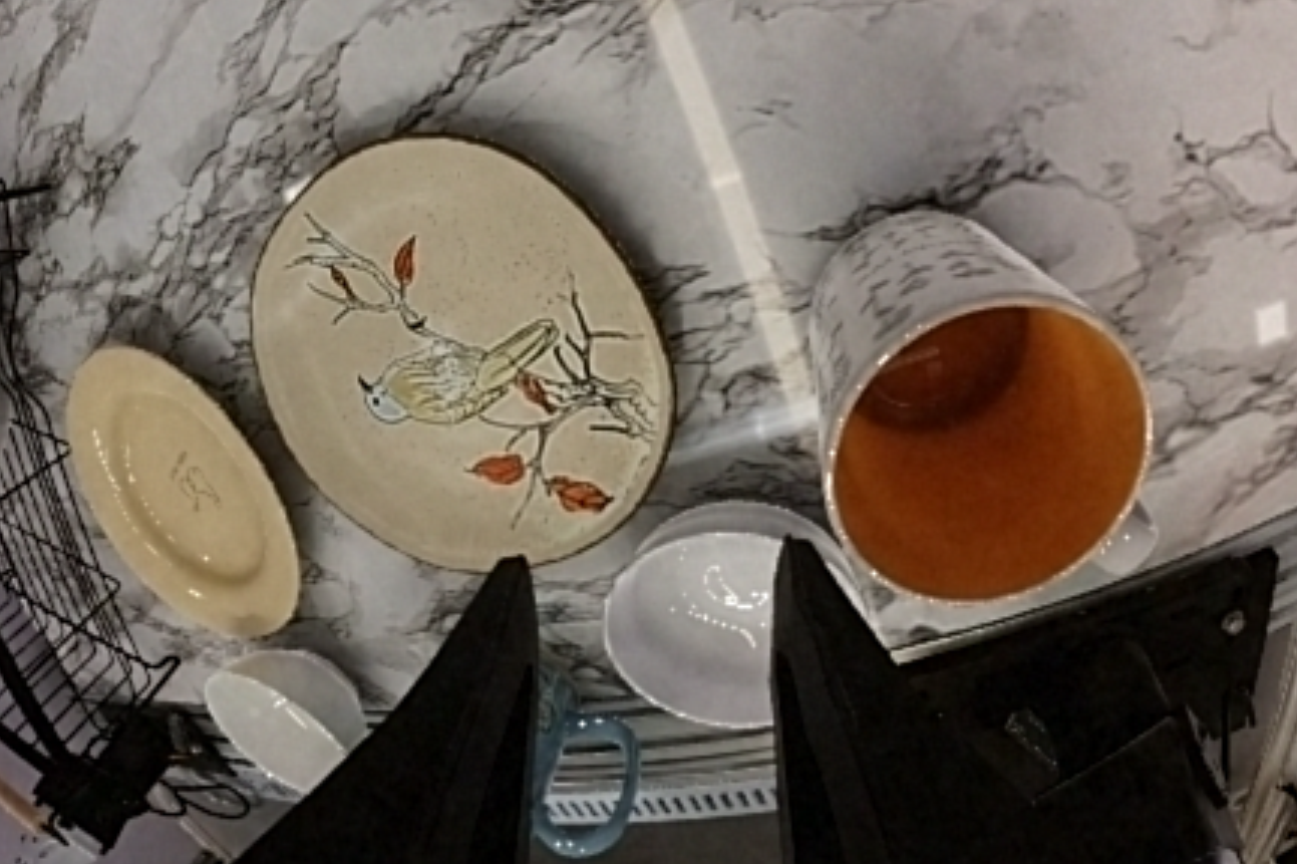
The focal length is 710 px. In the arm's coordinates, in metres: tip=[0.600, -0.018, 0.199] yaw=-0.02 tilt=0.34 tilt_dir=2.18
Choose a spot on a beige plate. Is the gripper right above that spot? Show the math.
Beige plate: at (534, 410)
Spot straight below the gripper: (734, 267)
Error right in the picture ≈ -0.082 m
Error up in the picture ≈ -0.063 m
Picture right, in the arm's axes = (cos(yaw), sin(yaw)) = (cos(-0.02), sin(-0.02)) = (1.000, -0.020)
Picture up, in the arm's axes = (-sin(yaw), cos(yaw)) = (0.020, 1.000)
Move = error right · picture right + error up · picture up = -0.082 · (1.000, -0.020) + (-0.063) · (0.020, 1.000) = (-0.083, -0.061) m
Target = tip + move = (0.600, -0.018) + (-0.083, -0.061) = (0.517, -0.079) m
Length of the move = √((-0.083)² + (-0.061)²) = 0.103 m
Lined up (within 0.02 m)? 0.103 ≥ 0.02, so no
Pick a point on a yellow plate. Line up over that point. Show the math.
Yellow plate: at (200, 489)
Spot straight below the gripper: (734, 267)
Error right in the picture ≈ -0.313 m
Error up in the picture ≈ -0.140 m
Picture right, in the arm's axes = (cos(yaw), sin(yaw)) = (cos(-0.02), sin(-0.02)) = (1.000, -0.020)
Picture up, in the arm's axes = (-sin(yaw), cos(yaw)) = (0.020, 1.000)
Move = error right · picture right + error up · picture up = -0.313 · (1.000, -0.020) + (-0.140) · (0.020, 1.000) = (-0.316, -0.134) m
Target = tip + move = (0.600, -0.018) + (-0.316, -0.134) = (0.284, -0.152) m
Length of the move = √((-0.316)² + (-0.134)²) = 0.343 m
Lined up already (within 0.02 m)? 0.343 ≥ 0.02, so no
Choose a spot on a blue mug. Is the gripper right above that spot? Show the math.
Blue mug: at (552, 675)
Spot straight below the gripper: (734, 267)
Error right in the picture ≈ -0.085 m
Error up in the picture ≈ -0.217 m
Picture right, in the arm's axes = (cos(yaw), sin(yaw)) = (cos(-0.02), sin(-0.02)) = (1.000, -0.020)
Picture up, in the arm's axes = (-sin(yaw), cos(yaw)) = (0.020, 1.000)
Move = error right · picture right + error up · picture up = -0.085 · (1.000, -0.020) + (-0.217) · (0.020, 1.000) = (-0.089, -0.215) m
Target = tip + move = (0.600, -0.018) + (-0.089, -0.215) = (0.511, -0.233) m
Length of the move = √((-0.089)² + (-0.215)²) = 0.233 m
Lined up (within 0.02 m)? 0.233 ≥ 0.02, so no
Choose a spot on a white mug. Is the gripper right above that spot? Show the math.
White mug: at (940, 332)
Spot straight below the gripper: (734, 267)
Error right in the picture ≈ 0.080 m
Error up in the picture ≈ -0.018 m
Picture right, in the arm's axes = (cos(yaw), sin(yaw)) = (cos(-0.02), sin(-0.02)) = (1.000, -0.020)
Picture up, in the arm's axes = (-sin(yaw), cos(yaw)) = (0.020, 1.000)
Move = error right · picture right + error up · picture up = 0.080 · (1.000, -0.020) + (-0.018) · (0.020, 1.000) = (0.080, -0.020) m
Target = tip + move = (0.600, -0.018) + (0.080, -0.020) = (0.680, -0.038) m
Length of the move = √(0.080² + (-0.020)²) = 0.082 m
Lined up (within 0.02 m)? 0.082 ≥ 0.02, so no
